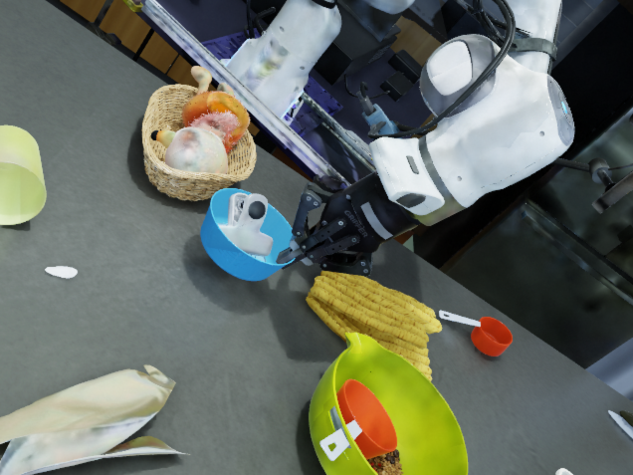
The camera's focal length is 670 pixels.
please estimate depth for the red measuring cup at <493, 333>
Answer in a sentence.
As far as I can tell, the red measuring cup at <493, 333> is 1135 mm from the camera.
Measure the crumpled packet at <108, 417> to the yellow green cup at <12, 190>, straight line. Answer in a sentence.
The distance from the crumpled packet at <108, 417> to the yellow green cup at <12, 190> is 274 mm.
Can you tell how far the yellow green cup at <12, 190> is from the camera? Answer in a sentence.
The yellow green cup at <12, 190> lies at roughly 699 mm from the camera.
